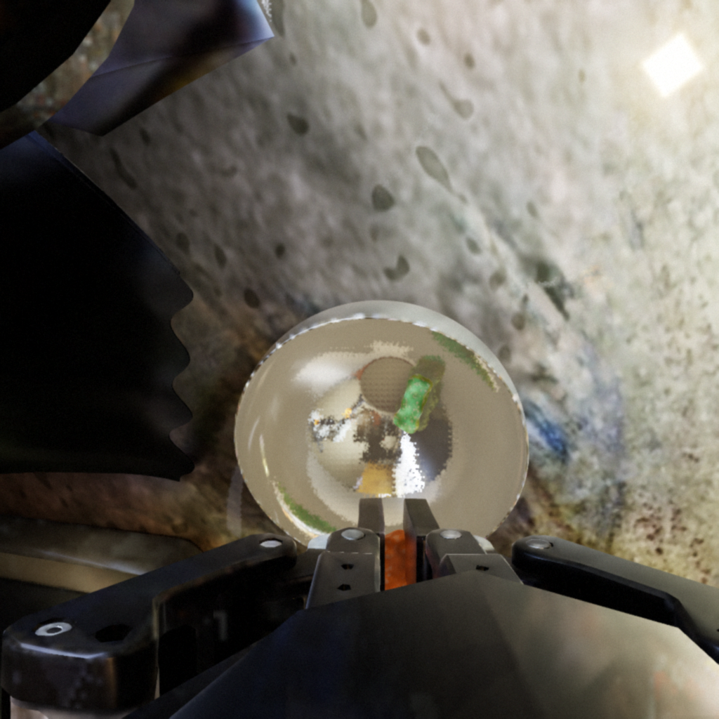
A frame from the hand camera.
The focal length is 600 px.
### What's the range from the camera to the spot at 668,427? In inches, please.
11

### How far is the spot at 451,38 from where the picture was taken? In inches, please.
9

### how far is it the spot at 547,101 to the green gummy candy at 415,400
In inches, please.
6

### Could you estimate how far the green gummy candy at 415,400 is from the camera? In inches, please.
11

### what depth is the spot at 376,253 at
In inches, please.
11

